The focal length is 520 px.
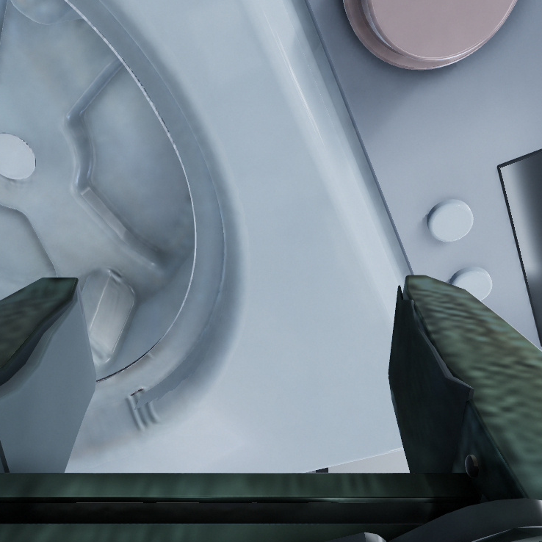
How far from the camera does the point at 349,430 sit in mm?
236

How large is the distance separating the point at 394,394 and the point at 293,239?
0.307 feet

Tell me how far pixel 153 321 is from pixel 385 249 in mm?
147

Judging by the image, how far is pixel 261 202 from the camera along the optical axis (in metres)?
0.172

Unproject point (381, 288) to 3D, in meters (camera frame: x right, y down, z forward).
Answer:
(0.041, 0.006, 0.192)

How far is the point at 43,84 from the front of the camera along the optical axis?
254 mm

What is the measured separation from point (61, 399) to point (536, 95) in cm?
16.1

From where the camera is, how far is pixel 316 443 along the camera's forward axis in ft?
0.794

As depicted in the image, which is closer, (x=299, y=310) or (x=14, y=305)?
(x=14, y=305)

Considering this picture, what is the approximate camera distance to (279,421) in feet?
0.769

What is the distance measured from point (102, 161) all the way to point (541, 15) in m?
0.224

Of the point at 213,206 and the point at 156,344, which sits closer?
the point at 213,206

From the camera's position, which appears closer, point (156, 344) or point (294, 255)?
point (294, 255)

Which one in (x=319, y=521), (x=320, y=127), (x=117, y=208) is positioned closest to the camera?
(x=319, y=521)

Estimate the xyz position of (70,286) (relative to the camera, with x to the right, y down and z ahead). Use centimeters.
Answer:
(-3.4, 0.3, 8.7)

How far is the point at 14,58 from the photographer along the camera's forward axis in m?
0.248

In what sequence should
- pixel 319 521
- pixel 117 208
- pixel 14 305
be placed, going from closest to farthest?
1. pixel 319 521
2. pixel 14 305
3. pixel 117 208

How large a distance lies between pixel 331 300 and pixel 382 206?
4.0 centimetres

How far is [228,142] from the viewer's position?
6.31 inches

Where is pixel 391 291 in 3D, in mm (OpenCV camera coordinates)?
(46, 8, 199)

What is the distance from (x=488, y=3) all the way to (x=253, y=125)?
7.0 cm

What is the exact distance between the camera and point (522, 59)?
15.6 cm

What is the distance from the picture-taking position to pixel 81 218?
0.975 ft
